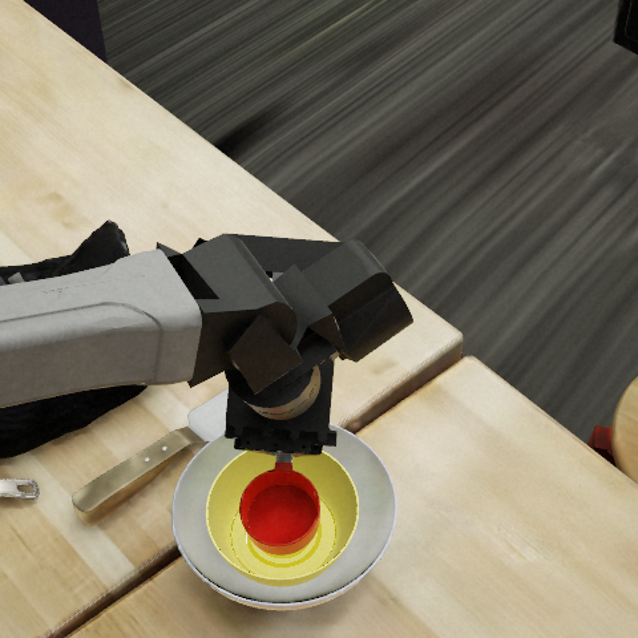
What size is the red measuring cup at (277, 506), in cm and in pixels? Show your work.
Actual size ~ 6.6 cm
Edge pixels: (256, 476), (305, 546)
Apparent size = sqrt((305 - 256)**2 + (546 - 476)**2) = 85 px
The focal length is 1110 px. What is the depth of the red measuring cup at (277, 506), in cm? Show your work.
Distance from the camera = focal length * actual size / apparent size = 1110 * 6.6 / 85 = 86.2 cm
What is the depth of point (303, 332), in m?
0.67
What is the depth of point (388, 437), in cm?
100.8
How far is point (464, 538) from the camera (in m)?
0.94
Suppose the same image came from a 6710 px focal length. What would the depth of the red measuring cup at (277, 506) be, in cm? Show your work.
Distance from the camera = focal length * actual size / apparent size = 6710 * 6.6 / 85 = 521.0 cm
